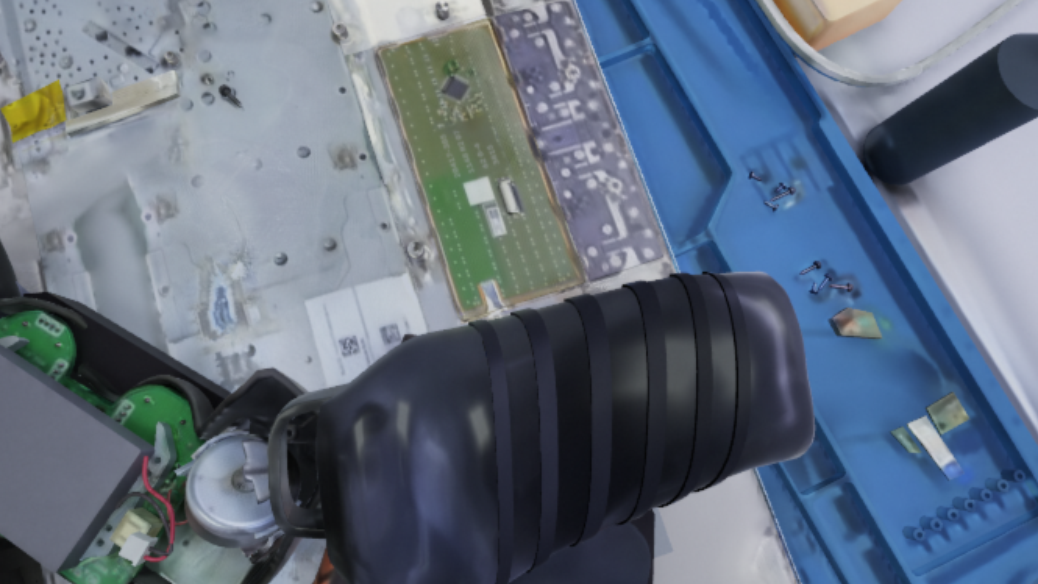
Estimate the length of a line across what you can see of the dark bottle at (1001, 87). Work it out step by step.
Physical size ≈ 2.6 cm
Endpoints: (983, 53), (1022, 126)
Size in the image = √((1022 - 983)² + (126 - 53)²) = 83 px
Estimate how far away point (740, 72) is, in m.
0.200
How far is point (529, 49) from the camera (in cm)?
19.0
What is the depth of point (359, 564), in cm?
7.9
